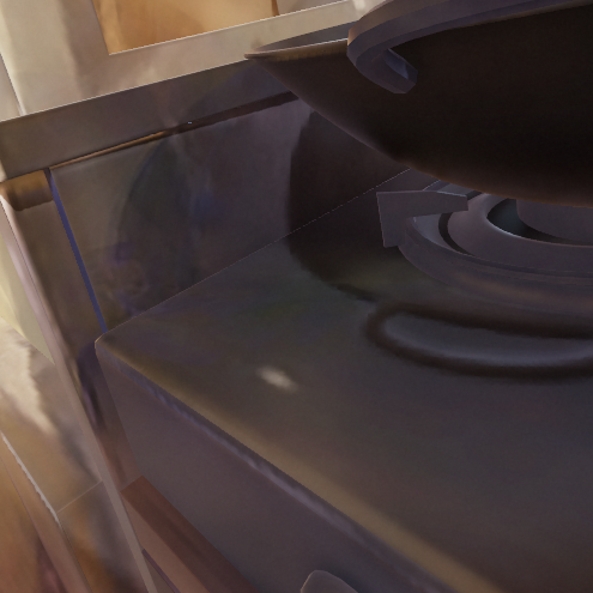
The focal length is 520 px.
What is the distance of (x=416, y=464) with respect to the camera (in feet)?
0.50

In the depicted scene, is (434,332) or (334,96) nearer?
(334,96)

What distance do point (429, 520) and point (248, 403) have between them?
0.240 feet

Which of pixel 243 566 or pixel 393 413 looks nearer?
pixel 393 413

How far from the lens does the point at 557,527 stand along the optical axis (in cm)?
13.0

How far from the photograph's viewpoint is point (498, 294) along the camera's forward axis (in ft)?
0.71

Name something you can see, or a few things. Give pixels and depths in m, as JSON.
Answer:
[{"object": "pot support", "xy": [401, 210], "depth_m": 0.258}, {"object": "black wok", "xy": [531, 41], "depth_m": 0.102}]

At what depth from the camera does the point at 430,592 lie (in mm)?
128

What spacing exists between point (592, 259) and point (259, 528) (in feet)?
0.56

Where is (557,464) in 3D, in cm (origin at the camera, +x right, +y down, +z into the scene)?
(6.6, 4.2, 14.5)

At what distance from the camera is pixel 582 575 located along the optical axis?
12.0 centimetres

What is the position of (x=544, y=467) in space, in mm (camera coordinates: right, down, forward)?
(63, 43, 144)

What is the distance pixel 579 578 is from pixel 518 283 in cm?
11.6

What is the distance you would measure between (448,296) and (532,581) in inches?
4.81

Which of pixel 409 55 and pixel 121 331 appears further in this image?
pixel 121 331

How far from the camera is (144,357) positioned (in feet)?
0.75

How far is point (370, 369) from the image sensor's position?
0.19 meters

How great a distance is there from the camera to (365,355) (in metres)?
0.20
